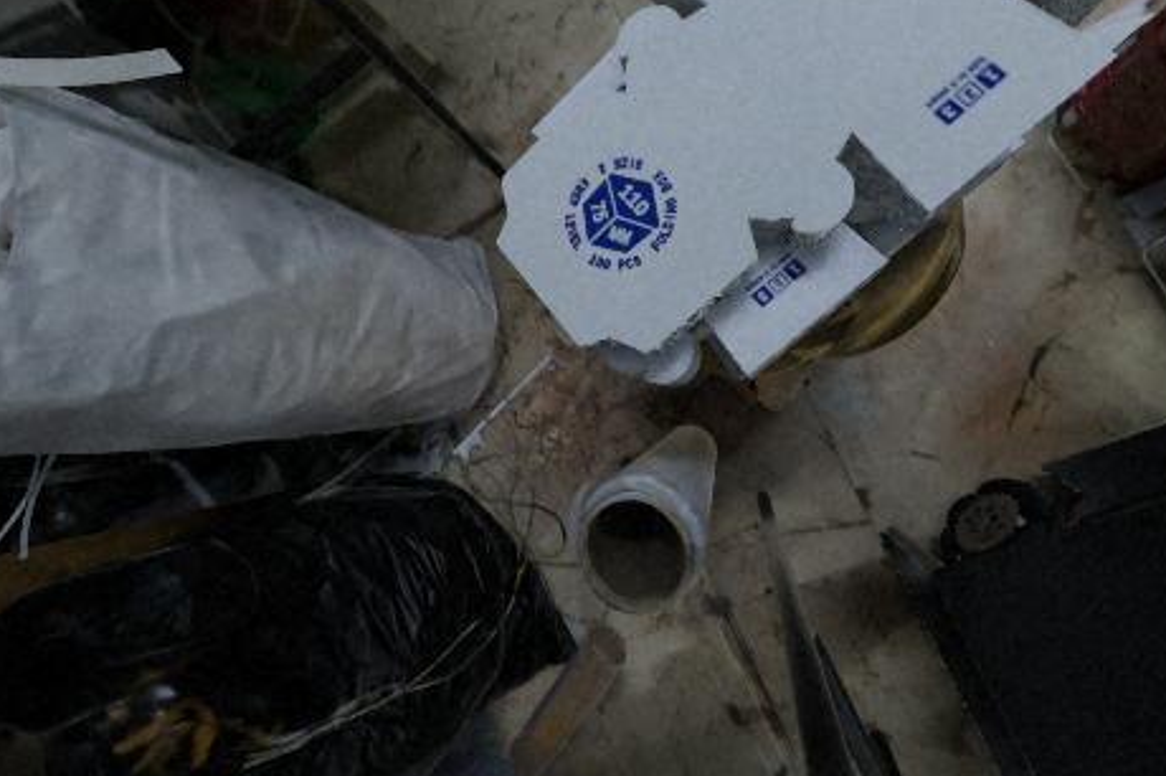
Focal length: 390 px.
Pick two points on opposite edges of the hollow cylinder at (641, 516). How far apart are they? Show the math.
Real size ≈ 10.3 cm
Edge pixels: (583, 510), (709, 525)
Apparent size = √((709 - 583)² + (525 - 510)²) = 127 px
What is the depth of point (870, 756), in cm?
31.5
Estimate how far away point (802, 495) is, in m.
0.761
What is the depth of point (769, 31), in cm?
24.5
